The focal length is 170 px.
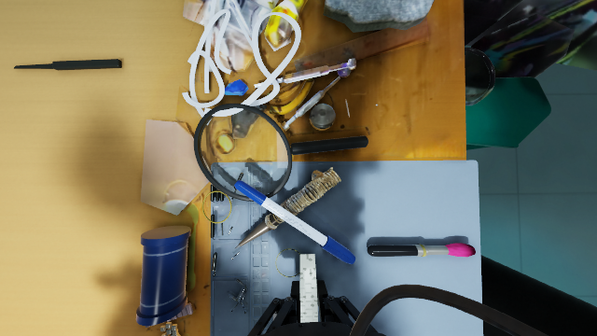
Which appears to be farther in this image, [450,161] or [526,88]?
[526,88]

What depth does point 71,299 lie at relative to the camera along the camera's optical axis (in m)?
0.183

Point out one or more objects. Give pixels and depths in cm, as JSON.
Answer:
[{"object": "blue cylinder", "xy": [163, 262], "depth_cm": 15.1}, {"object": "grey metal cylinder", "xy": [324, 111], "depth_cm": 17.9}, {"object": "tan card sheet", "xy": [171, 161], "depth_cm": 18.4}, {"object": "black magnifying glass", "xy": [229, 161], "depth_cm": 17.0}]

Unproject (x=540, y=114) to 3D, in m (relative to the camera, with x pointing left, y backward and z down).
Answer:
(-0.710, -0.509, -0.157)

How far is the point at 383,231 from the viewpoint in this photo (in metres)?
0.182

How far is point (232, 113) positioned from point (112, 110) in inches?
5.60

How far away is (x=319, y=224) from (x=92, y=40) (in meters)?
0.319

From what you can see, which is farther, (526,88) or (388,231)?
(526,88)

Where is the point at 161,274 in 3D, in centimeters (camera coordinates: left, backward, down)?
(11.8, -15.0, 9.2)

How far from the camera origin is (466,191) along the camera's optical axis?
0.601 feet

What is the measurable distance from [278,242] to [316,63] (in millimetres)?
195

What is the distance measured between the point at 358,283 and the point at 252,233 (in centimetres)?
12.2

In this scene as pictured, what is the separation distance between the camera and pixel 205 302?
18.3 cm

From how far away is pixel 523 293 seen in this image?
9.10 inches

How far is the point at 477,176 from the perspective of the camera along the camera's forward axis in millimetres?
184

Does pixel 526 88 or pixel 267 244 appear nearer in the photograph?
pixel 267 244

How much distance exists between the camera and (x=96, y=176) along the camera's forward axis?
18.7 cm

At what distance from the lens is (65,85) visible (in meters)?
0.189
